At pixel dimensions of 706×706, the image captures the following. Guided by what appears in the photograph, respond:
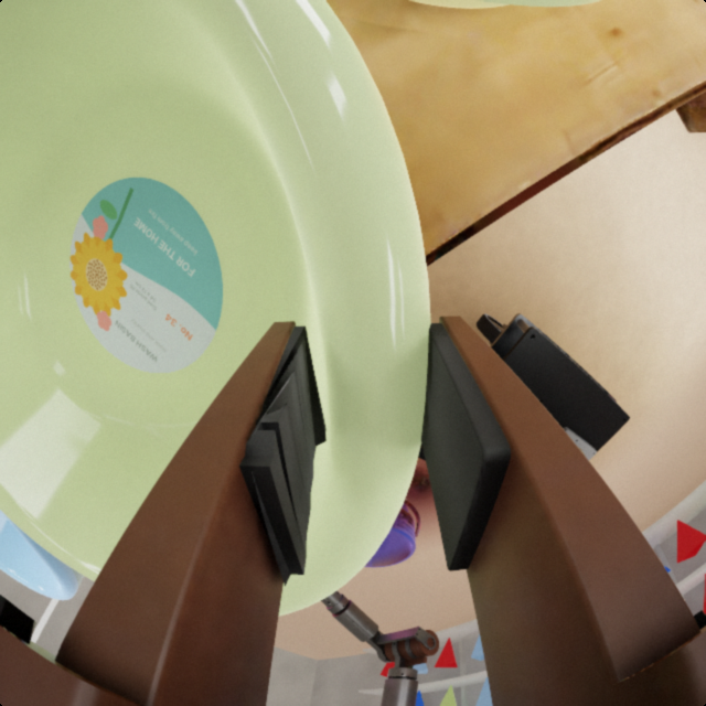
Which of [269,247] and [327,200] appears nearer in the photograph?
[327,200]

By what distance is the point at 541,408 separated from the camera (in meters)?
0.035

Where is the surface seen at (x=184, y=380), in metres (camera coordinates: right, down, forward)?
(-0.121, 0.019, 0.226)

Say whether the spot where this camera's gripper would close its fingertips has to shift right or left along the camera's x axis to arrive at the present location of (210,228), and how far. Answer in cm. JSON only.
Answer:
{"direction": "left", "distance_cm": 8.6}

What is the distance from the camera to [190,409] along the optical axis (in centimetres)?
23.5

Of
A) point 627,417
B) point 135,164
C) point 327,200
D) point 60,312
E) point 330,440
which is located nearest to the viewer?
point 327,200

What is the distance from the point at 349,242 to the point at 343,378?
0.081 feet

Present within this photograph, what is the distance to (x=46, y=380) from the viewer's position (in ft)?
0.678

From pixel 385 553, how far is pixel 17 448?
132.8 cm

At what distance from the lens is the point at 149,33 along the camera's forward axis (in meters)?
0.068

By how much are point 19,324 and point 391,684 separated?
85.1 centimetres

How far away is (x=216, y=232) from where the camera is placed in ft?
0.584

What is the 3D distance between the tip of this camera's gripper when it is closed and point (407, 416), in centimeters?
1.1

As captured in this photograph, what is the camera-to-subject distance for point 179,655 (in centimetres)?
1.4

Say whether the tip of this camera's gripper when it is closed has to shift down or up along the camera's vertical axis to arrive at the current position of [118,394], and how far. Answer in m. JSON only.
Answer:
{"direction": "down", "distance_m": 0.028}

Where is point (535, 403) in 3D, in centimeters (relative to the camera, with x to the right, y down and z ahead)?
(2.2, 0.6, 3.6)

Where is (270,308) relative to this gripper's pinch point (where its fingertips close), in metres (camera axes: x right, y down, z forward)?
(-0.051, -0.032, 0.125)

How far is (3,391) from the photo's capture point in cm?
17.0

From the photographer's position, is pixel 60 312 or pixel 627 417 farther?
pixel 627 417

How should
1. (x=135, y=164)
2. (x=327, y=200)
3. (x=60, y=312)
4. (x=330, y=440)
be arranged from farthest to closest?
(x=60, y=312)
(x=135, y=164)
(x=330, y=440)
(x=327, y=200)

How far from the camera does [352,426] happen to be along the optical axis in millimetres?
65

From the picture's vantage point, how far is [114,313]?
206 millimetres

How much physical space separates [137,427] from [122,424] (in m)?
0.014

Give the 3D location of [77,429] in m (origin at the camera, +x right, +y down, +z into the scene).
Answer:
(-0.226, 0.063, 0.213)

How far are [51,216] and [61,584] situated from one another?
377 mm

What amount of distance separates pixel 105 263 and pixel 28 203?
0.302 ft
